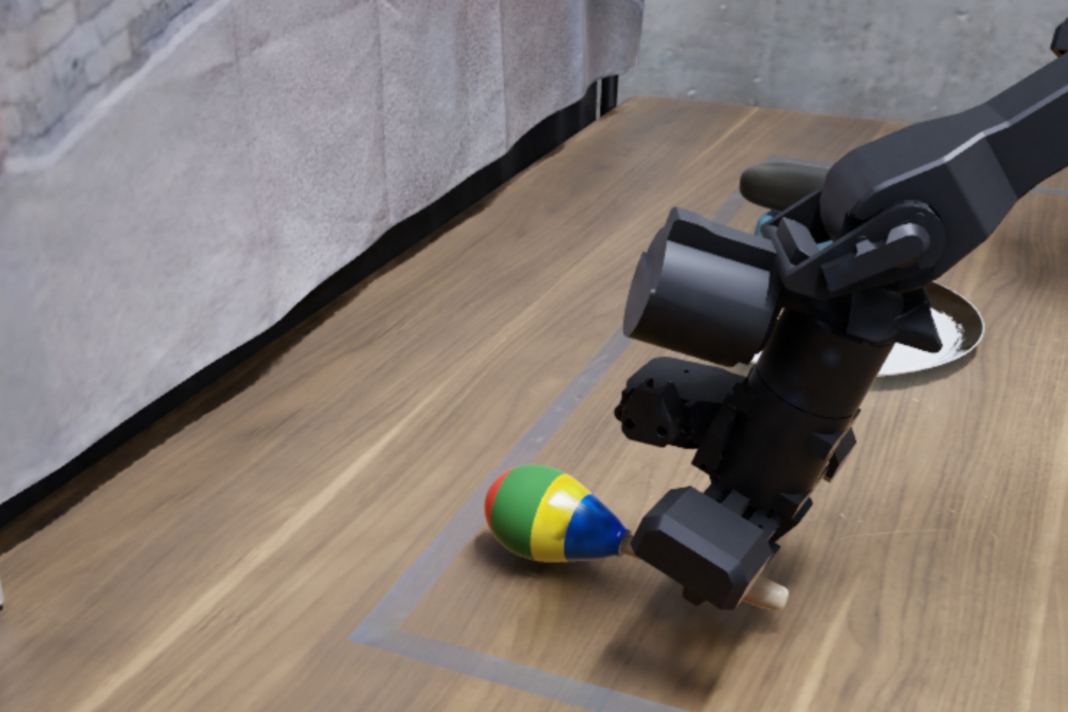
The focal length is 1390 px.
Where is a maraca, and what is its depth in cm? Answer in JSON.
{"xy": [550, 527], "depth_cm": 81.5}
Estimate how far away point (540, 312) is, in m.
1.213
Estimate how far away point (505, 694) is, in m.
0.743
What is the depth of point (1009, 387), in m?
1.084
